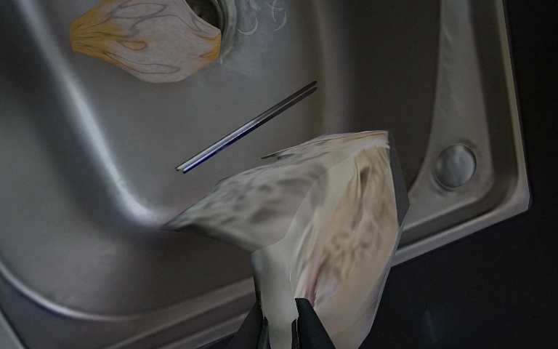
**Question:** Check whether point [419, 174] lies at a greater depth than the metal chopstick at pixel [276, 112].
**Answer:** nope

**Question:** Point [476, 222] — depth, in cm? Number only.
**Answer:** 23.6

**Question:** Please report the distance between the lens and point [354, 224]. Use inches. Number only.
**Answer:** 5.7

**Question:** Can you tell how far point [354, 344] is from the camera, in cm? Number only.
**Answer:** 21.4

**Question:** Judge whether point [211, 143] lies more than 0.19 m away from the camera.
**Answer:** yep

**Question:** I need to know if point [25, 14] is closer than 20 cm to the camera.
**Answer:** nope

